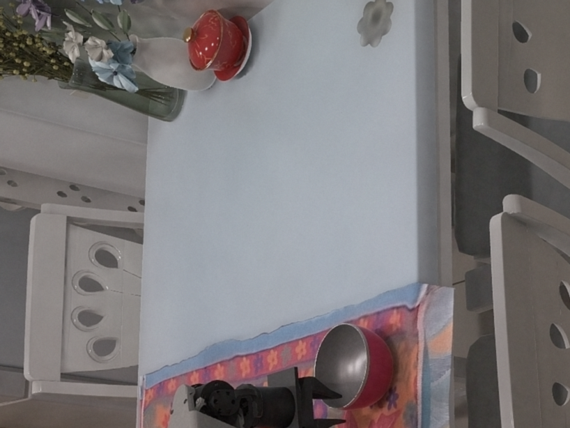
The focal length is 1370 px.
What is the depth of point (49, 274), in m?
2.615
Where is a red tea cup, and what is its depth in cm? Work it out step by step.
Location: (230, 57)
Edge pixels: (212, 69), (227, 19)
Apparent size = sqrt((227 - 212)**2 + (69 - 19)**2) = 52 px
Real size ~ 9.0 cm
Depth = focal length * real size / apparent size = 1370 * 9.0 / 52 = 237.1 cm
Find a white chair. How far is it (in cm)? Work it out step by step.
Location: (49, 327)
Edge pixels: (79, 398), (87, 207)
Apparent size = sqrt((87 - 79)**2 + (398 - 207)**2) = 191 px
Real size ~ 37.9 cm
Depth = focal length * real size / apparent size = 1370 * 37.9 / 191 = 271.8 cm
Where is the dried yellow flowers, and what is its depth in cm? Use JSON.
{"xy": [10, 45], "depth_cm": 237.3}
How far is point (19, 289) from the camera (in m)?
3.086
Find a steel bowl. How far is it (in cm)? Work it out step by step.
Location: (353, 354)
Edge pixels: (353, 324), (353, 409)
Apparent size = 409 - 324 = 85 px
Real size ~ 12.0 cm
Depth = focal length * real size / apparent size = 1370 * 12.0 / 85 = 193.4 cm
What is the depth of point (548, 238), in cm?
169.5
